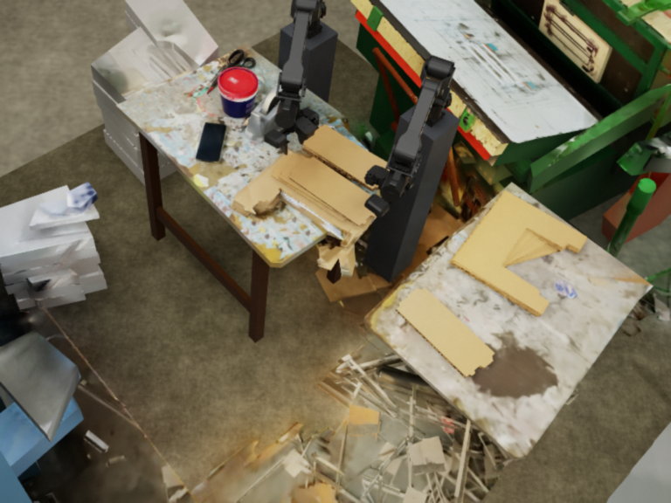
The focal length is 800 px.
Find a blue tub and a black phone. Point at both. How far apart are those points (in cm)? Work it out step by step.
Blue tub: at (229, 106), depth ≈ 261.1 cm
Black phone: at (209, 146), depth ≈ 256.7 cm
Offset across the image ≈ 14.9 cm
Depth offset = 261.1 - 256.7 = 4.4 cm
Straight-line distance = √(offset across the image² + depth offset²) = √(14.9² + 4.4²) = 15.5 cm
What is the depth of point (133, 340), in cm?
292.9
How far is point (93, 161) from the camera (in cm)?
338.5
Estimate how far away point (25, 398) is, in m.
1.930
